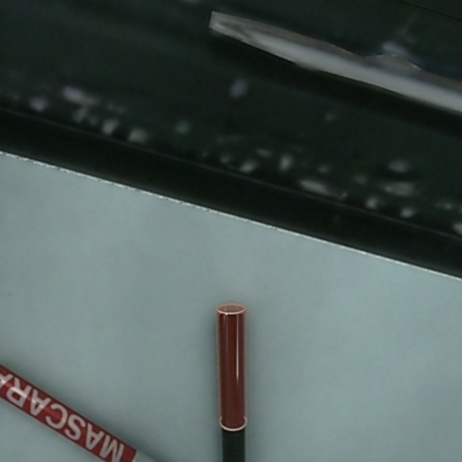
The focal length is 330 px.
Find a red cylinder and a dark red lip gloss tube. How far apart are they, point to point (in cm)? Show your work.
Red cylinder: pixel (46, 408), depth ≈ 17.3 cm
Dark red lip gloss tube: pixel (232, 389), depth ≈ 16.5 cm
Gap in the image plane ≈ 9.9 cm
Depth gap = 17.3 − 16.5 = 0.8 cm
Straight-line distance = √(gap in the image plane² + depth gap²) = √(9.9² + 0.8²) = 9.9 cm
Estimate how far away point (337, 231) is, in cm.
18.1
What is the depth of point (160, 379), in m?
0.182
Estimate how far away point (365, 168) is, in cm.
15.5
